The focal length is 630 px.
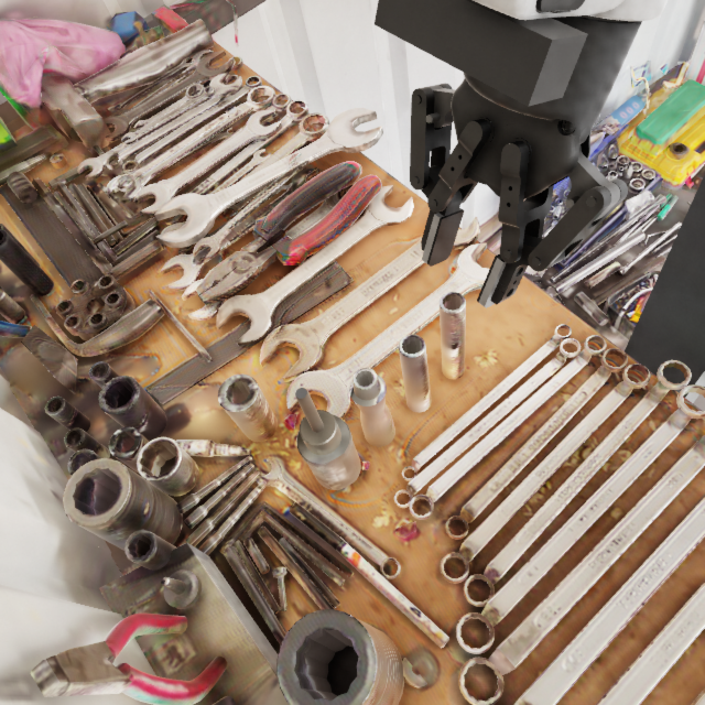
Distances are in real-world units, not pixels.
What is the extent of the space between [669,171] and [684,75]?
0.325m

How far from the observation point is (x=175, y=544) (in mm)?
472

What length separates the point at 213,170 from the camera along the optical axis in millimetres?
666

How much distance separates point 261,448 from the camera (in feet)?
1.640

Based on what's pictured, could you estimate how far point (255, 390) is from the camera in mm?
455

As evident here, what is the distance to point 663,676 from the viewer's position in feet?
1.267

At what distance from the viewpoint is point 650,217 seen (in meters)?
1.864

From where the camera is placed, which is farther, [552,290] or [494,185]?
[552,290]

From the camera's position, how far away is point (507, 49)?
0.247 m

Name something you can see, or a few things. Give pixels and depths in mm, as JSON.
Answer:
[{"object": "deep socket", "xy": [241, 398], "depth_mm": 481}, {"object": "ring wrench", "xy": [567, 413], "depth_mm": 471}, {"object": "open end wrench", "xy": [231, 90], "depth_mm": 700}]

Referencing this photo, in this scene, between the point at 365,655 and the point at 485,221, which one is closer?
the point at 365,655

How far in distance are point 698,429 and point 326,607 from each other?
11.57 inches

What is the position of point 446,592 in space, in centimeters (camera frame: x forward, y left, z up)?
(42.8, -6.4, -16.2)

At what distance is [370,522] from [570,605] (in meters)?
0.142

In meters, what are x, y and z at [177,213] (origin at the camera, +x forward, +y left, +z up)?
(0.625, 0.172, 0.138)

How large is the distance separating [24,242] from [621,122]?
5.695 feet

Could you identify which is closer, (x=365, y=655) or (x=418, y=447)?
(x=365, y=655)

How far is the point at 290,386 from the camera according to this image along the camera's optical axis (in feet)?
1.693
